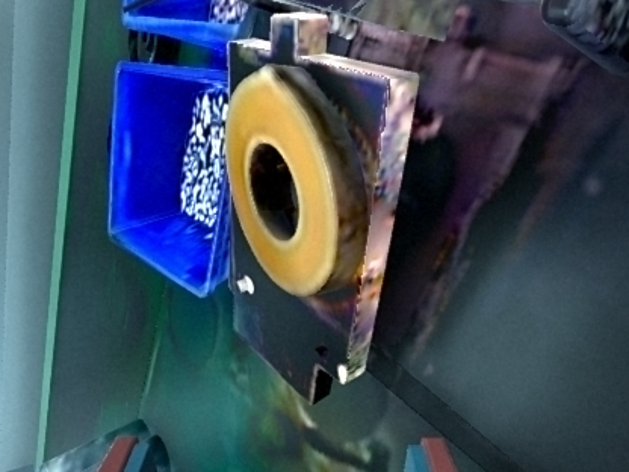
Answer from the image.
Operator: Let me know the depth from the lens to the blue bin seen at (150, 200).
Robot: approximately 334 mm
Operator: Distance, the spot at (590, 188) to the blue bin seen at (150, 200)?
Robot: approximately 289 mm
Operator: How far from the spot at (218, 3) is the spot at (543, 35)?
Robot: approximately 222 mm
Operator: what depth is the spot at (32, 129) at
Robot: approximately 811 mm
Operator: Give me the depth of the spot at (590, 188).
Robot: approximately 128 mm
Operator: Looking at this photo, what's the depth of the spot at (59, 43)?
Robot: approximately 652 mm
